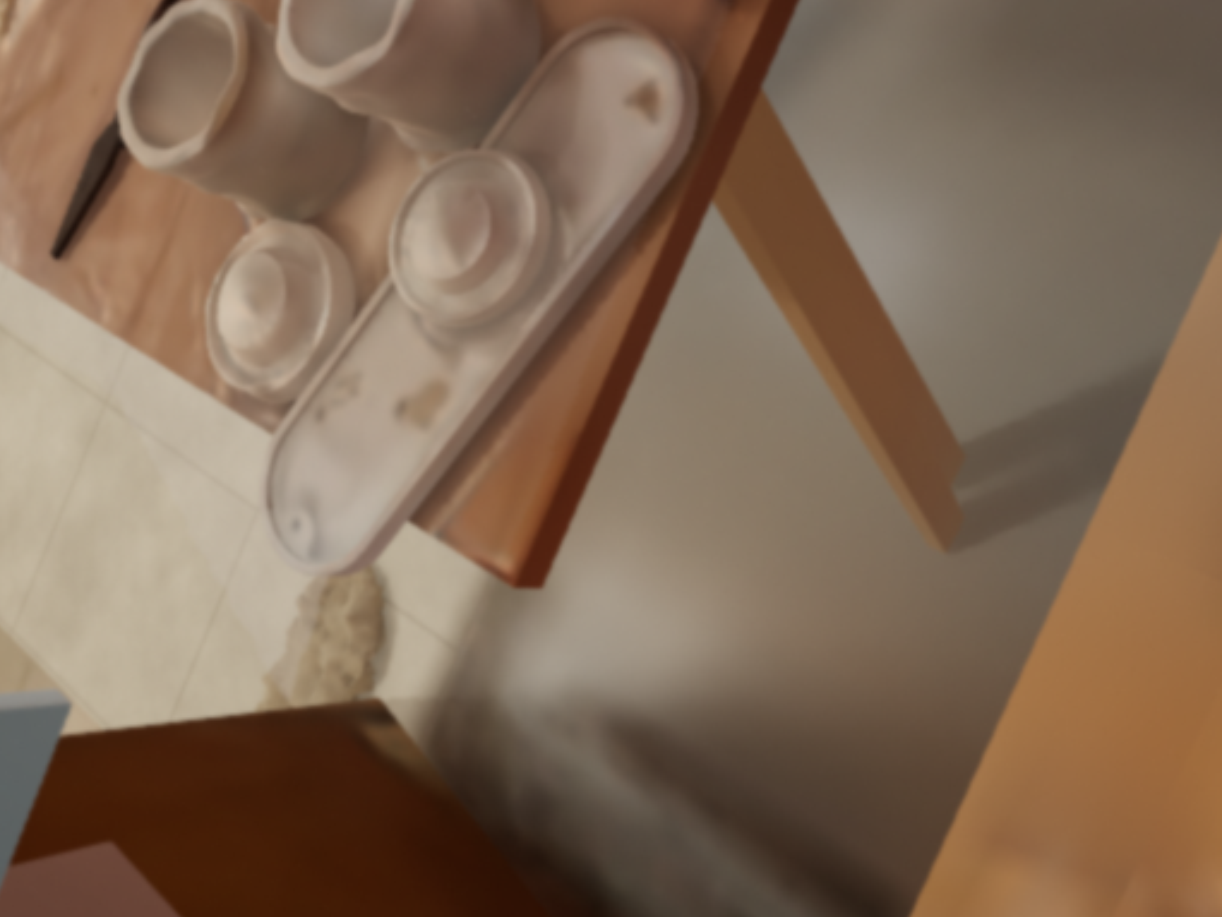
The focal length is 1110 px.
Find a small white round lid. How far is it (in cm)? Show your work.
Pixel: (262, 310)
Endpoints: (225, 380), (327, 237)
Size in pixels = sqrt((327 - 225)**2 + (380 - 237)**2) = 176 px
Physical size ~ 8.1 cm
Depth = focal length * physical size / size in pixels = 1110 * 8.1 / 176 = 51.1 cm
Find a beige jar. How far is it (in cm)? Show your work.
Pixel: (267, 145)
Endpoints: (134, 57), (359, 162)
Size in pixels = sqrt((359 - 134)**2 + (162 - 57)**2) = 248 px
Physical size ~ 10.8 cm
Depth = focal length * physical size / size in pixels = 1110 * 10.8 / 248 = 48.3 cm
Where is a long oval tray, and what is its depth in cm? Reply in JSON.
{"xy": [349, 416], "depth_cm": 47.2}
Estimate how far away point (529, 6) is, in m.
0.463
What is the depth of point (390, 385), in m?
0.463
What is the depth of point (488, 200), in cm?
43.1
